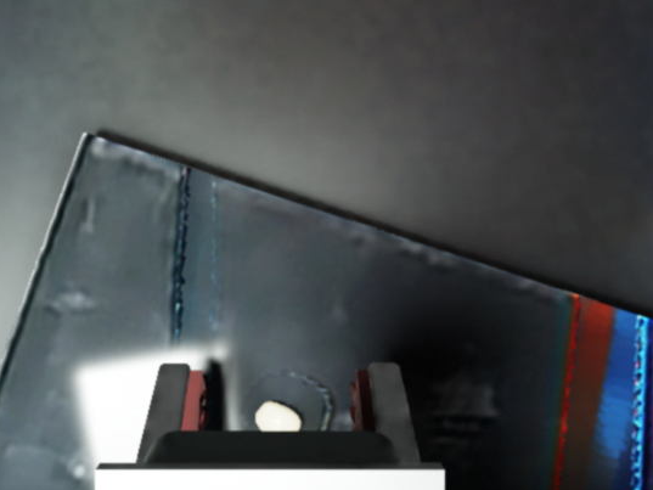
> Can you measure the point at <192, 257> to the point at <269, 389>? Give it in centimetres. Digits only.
3.1
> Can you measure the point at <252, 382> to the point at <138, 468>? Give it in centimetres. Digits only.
11.8
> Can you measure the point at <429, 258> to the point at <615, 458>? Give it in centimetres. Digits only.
5.4
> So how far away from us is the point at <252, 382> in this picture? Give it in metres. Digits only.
0.193
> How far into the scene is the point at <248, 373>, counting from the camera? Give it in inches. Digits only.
7.6
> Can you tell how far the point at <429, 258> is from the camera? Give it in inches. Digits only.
7.7
